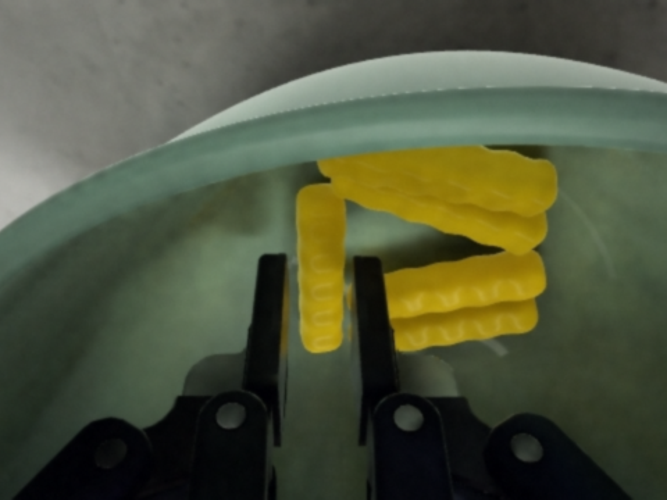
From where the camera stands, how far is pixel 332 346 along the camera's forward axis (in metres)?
0.160

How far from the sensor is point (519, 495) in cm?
8.7

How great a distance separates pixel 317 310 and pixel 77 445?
0.073 meters

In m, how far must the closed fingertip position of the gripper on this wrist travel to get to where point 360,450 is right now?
0.068

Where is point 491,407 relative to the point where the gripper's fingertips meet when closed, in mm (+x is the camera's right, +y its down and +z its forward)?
(51, 40, 37)

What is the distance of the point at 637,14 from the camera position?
11.8cm

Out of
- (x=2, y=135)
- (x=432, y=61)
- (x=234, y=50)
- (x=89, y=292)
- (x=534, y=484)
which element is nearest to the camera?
(x=432, y=61)

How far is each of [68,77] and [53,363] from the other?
7.3 centimetres

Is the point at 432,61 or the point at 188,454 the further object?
the point at 188,454

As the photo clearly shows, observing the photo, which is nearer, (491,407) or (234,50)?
(234,50)

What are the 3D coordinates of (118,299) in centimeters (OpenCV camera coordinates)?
(-4.6, 1.0, 11.9)

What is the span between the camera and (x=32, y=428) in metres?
0.106

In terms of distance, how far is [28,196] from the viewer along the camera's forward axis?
16.5cm

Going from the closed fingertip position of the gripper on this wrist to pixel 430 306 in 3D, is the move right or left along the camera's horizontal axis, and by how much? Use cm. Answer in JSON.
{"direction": "right", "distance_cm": 2.9}

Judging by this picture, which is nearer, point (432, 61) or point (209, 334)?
point (432, 61)

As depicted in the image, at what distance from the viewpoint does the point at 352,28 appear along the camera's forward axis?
12.5 cm

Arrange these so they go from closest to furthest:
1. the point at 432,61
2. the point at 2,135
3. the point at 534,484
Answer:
the point at 432,61 < the point at 534,484 < the point at 2,135

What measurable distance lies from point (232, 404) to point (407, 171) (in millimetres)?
55

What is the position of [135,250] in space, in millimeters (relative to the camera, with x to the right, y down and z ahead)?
(-40, 0, 114)

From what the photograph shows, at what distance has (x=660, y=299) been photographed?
13.6 centimetres

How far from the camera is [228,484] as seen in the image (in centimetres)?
8.5

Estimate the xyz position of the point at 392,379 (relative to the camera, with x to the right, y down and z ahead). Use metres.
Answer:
(0.011, 0.024, 0.103)

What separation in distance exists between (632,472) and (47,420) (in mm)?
140

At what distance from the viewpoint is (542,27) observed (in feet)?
0.398

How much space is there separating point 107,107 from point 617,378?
0.151 meters

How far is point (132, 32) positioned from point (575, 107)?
0.385 ft

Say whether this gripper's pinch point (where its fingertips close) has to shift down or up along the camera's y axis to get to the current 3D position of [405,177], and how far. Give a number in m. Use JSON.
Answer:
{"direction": "up", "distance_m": 0.023}
